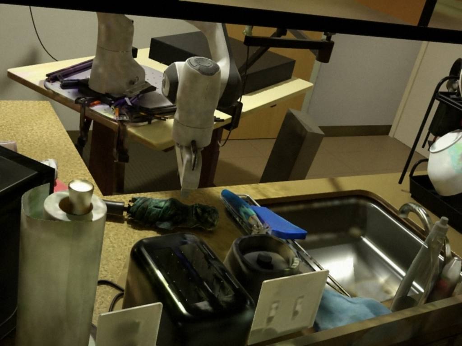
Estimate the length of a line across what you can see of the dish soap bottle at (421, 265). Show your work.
True span ≈ 4.7 cm
Edge pixels: (412, 261), (433, 271)
Span in pixels = √((433 - 412)² + (271 - 261)²) = 23 px
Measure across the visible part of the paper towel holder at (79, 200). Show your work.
True span ≈ 3.0 cm
Edge pixels: (69, 197), (91, 197)
Span in pixels = 91 - 69 = 22 px
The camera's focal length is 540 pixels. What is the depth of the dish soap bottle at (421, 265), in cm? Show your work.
Distance from the camera = focal length · true span / span in pixels = 540 · 4.7 / 23 = 110.3 cm
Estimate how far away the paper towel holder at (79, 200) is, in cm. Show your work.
Distance from the camera = focal length · true span / span in pixels = 540 · 3.0 / 22 = 73.6 cm
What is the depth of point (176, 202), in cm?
126.7
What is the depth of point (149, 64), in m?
2.25
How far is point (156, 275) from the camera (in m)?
0.85
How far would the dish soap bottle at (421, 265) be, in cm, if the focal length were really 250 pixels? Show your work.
Distance from the camera = focal length · true span / span in pixels = 250 · 4.7 / 23 = 51.1 cm
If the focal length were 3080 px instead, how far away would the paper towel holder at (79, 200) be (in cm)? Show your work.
Distance from the camera = focal length · true span / span in pixels = 3080 · 3.0 / 22 = 420.0 cm
